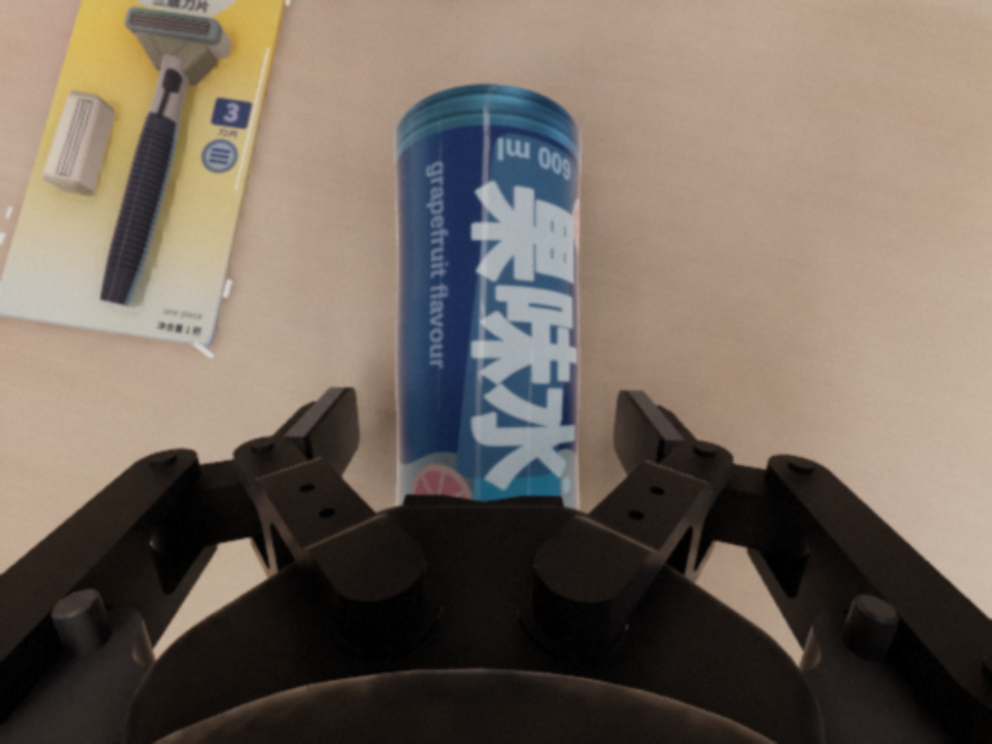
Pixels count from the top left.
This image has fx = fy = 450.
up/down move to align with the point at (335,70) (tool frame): 0.125 metres up
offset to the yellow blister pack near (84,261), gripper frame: 0.172 metres left, then 0.044 metres up, then 0.056 metres forward
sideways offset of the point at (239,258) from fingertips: 0.108 metres left
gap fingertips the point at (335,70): 0.173 metres
